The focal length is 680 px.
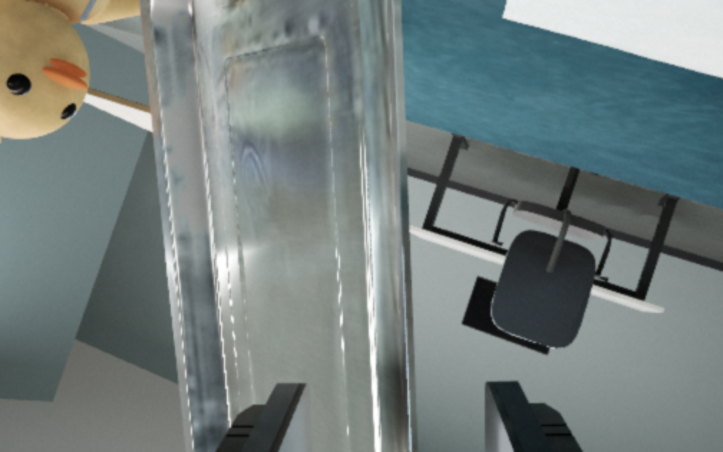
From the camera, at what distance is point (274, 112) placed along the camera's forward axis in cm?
20.6

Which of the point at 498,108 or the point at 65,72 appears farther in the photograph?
the point at 498,108

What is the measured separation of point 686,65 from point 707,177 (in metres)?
0.313

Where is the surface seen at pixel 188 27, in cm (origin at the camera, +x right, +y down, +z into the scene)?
(-6.7, -7.6, 26.4)

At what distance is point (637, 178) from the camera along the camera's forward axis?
2.790ft

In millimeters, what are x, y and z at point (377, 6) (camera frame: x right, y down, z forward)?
(3, -39, 122)

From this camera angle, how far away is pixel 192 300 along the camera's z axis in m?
0.283

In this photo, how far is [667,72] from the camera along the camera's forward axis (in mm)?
494

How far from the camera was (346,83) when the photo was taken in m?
0.165

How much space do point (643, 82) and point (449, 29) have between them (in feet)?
0.515

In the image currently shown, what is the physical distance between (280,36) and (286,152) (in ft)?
0.109

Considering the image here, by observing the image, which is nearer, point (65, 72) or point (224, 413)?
point (224, 413)

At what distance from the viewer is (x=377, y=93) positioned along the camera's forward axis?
126 millimetres

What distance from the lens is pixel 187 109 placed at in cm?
26.9

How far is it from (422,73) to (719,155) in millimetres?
298

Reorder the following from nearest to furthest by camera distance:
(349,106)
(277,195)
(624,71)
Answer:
1. (349,106)
2. (277,195)
3. (624,71)

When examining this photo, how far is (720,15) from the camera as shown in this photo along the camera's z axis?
385 mm

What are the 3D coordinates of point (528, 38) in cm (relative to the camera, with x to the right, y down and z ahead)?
(12.7, -14.3, 51.9)

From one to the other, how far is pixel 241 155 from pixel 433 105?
623mm

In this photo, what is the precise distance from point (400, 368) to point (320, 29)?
0.089 m

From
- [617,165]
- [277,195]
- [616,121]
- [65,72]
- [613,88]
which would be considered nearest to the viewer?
[277,195]

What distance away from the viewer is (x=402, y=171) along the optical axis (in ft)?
0.485

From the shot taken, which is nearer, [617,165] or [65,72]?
[65,72]
